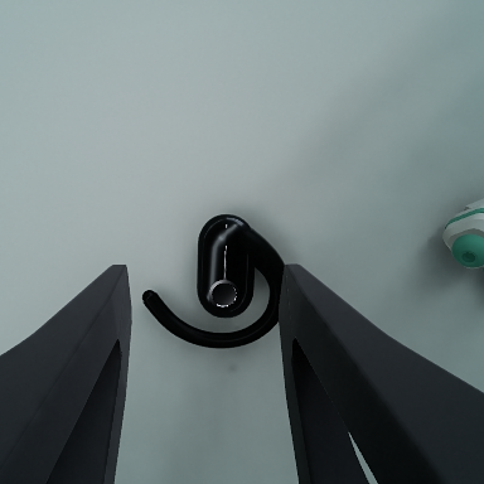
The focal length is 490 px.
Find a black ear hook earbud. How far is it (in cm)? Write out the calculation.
Pixel: (227, 294)
Edge pixels: (182, 339), (269, 242)
Size in pixels = sqrt((269 - 182)**2 + (339 - 242)**2) = 130 px
Physical size ~ 3.9 cm
Depth = focal length * physical size / size in pixels = 490 * 3.9 / 130 = 14.7 cm
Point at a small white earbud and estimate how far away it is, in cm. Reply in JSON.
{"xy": [477, 232], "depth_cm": 12.2}
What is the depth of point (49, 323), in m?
0.067
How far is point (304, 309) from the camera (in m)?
0.078
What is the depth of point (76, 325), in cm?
6.6
